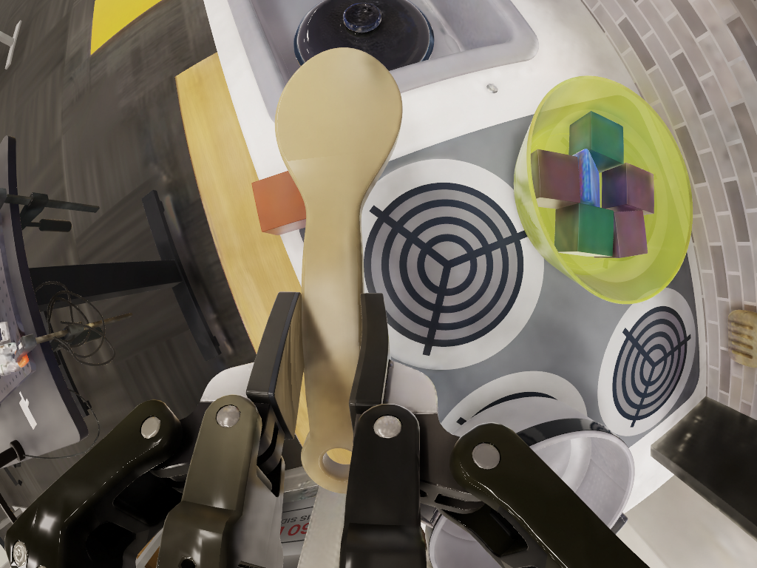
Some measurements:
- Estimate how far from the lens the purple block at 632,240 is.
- 0.142 meters
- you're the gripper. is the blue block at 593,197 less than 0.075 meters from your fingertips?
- no
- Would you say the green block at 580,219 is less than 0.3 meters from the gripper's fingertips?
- yes
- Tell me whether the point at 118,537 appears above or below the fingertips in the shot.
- below
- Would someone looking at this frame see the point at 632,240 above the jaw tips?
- yes
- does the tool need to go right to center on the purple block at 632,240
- yes
